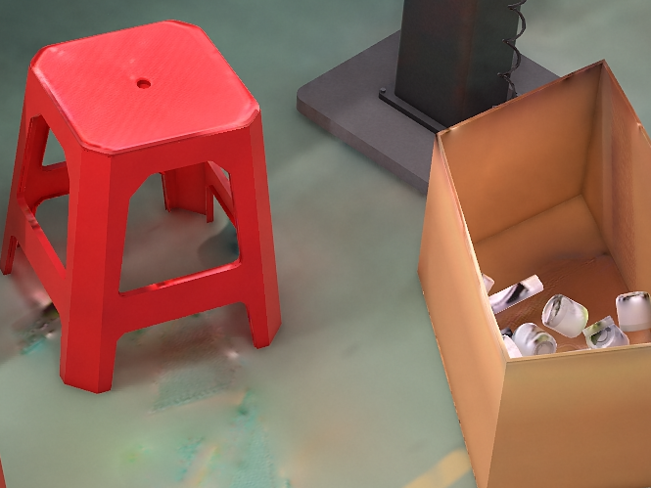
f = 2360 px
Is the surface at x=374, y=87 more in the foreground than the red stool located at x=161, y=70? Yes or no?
No

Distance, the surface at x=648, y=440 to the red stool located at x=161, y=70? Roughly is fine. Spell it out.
Ninety-five centimetres

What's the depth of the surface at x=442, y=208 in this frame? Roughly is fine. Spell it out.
Three hundred eighty-three centimetres

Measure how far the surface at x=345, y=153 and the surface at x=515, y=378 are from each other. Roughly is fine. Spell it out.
Ninety-three centimetres

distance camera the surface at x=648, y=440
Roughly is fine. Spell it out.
Three hundred sixty-four centimetres

